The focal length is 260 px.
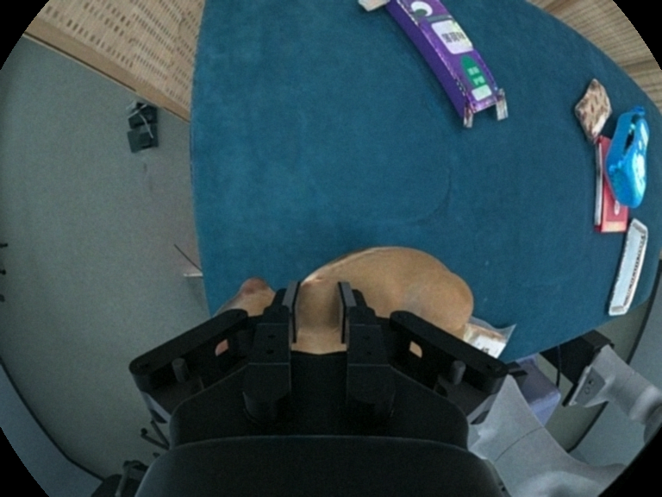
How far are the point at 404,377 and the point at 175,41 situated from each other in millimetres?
739

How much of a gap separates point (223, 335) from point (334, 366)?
0.152ft

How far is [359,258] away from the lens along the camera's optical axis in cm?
17.9

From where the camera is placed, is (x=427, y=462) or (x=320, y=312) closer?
(x=427, y=462)

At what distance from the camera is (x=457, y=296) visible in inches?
5.37

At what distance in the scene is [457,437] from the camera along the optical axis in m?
0.047

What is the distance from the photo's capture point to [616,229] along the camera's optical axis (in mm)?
318

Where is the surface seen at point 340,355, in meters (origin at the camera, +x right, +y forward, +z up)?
(0.003, 0.086, -0.037)

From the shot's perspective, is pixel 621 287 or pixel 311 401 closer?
pixel 311 401

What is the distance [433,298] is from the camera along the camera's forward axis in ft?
0.453

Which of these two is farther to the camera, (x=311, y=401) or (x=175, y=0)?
(x=175, y=0)

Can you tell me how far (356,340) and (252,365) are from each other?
1.41 inches

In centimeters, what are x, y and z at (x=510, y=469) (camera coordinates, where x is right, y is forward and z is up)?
(27.7, 22.3, -34.0)

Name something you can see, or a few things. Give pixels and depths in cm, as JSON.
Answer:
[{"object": "purple carton", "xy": [467, 78], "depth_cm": 24.2}, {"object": "blue detergent bottle", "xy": [618, 188], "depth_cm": 26.6}, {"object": "silver tray", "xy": [616, 308], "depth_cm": 38.7}, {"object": "packet", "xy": [591, 119], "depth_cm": 25.9}]

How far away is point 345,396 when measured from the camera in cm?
6.3

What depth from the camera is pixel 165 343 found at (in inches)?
3.09

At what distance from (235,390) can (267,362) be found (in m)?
0.013

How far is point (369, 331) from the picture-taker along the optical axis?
8.9 cm
